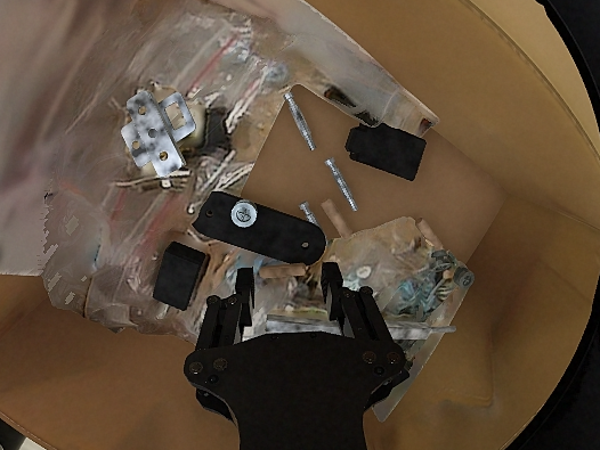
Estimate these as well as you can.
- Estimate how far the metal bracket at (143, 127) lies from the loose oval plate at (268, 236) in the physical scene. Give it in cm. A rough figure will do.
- 10 centimetres
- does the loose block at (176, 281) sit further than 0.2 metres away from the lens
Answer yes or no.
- no
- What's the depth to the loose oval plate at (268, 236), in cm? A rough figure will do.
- 19 centimetres
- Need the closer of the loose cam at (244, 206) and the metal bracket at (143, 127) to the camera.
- the metal bracket
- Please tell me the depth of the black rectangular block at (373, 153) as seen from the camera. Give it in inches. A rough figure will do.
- 7 inches
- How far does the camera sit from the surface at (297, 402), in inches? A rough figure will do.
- 4 inches
